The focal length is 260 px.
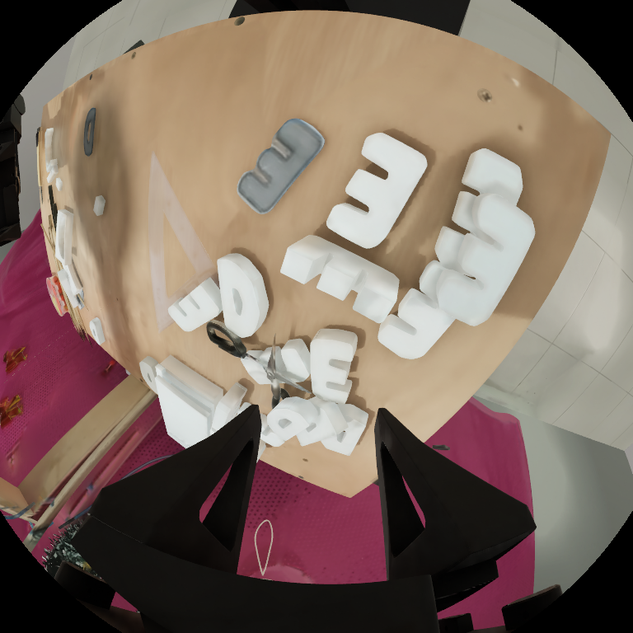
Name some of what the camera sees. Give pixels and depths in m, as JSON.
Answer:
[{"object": "clear triangle ruler", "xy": [191, 244], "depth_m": 0.195}]

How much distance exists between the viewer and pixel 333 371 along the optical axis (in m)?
0.191

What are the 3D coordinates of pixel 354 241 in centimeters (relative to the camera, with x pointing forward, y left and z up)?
(13.9, -2.2, 4.3)

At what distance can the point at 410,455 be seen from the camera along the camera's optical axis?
0.062 m

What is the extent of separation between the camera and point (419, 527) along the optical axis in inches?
2.61

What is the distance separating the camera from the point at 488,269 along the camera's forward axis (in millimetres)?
107

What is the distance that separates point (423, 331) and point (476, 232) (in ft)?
0.225

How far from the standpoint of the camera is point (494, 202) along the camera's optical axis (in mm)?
91

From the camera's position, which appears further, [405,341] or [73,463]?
[73,463]

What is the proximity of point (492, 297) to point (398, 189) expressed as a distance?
0.075 metres

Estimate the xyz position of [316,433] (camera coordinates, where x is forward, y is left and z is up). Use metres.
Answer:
(0.215, 0.000, -0.105)

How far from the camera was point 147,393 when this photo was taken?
393 mm

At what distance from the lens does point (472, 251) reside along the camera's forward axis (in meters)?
0.106

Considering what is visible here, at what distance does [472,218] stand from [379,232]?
52mm

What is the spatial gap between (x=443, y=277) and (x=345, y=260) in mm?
55

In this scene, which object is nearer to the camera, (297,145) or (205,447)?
(205,447)

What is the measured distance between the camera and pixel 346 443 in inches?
9.17
